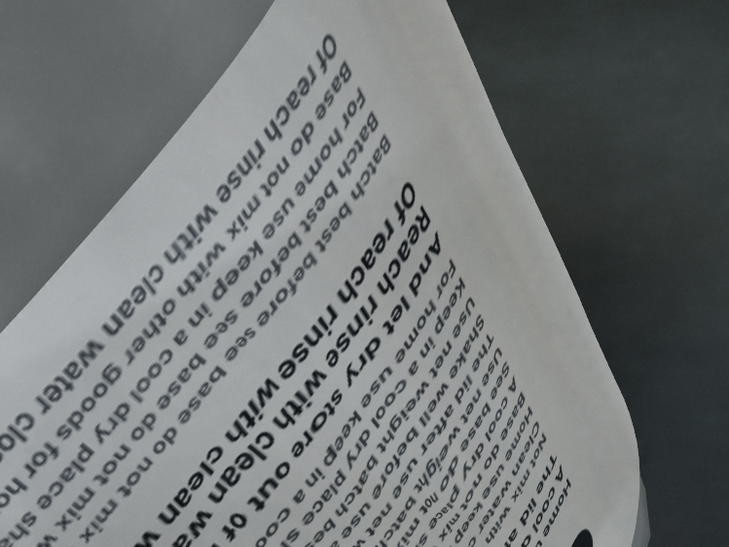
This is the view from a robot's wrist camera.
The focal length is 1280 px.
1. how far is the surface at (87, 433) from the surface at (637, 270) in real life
230mm
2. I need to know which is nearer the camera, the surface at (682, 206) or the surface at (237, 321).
the surface at (237, 321)
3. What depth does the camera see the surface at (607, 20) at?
359mm
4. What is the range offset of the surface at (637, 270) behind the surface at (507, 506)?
158mm
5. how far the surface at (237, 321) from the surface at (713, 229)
225mm
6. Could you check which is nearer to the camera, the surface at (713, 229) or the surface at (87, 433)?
the surface at (87, 433)
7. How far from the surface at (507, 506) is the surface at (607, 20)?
237mm
